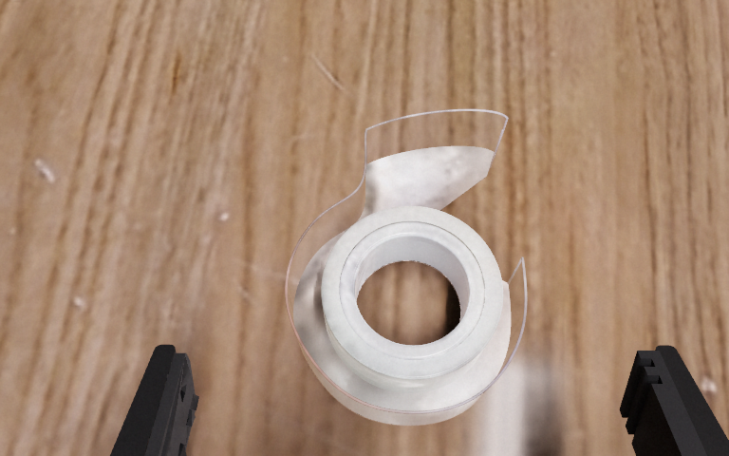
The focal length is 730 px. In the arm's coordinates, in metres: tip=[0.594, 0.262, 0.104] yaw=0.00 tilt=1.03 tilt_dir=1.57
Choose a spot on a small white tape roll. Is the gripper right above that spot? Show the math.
Small white tape roll: at (416, 161)
Going straight down, the gripper lands at: (401, 419)
Offset right in the picture ≈ 0.006 m
Offset up in the picture ≈ 0.073 m
Picture right, in the arm's axes = (cos(yaw), sin(yaw)) = (cos(0.00), sin(0.00)) = (1.000, 0.000)
Picture up, in the arm's axes = (-sin(yaw), cos(yaw)) = (0.000, 1.000)
Move = offset right × picture right + offset up × picture up = 0.006 × (1.000, 0.000) + 0.073 × (0.000, 1.000) = (0.006, 0.073) m
New position = tip + move = (0.594, 0.262) + (0.006, 0.073) = (0.600, 0.335) m
Distance to move = √(0.006² + 0.073²) = 0.073 m
Lined up (within 0.02 m)? 0.073 ≥ 0.02, so no
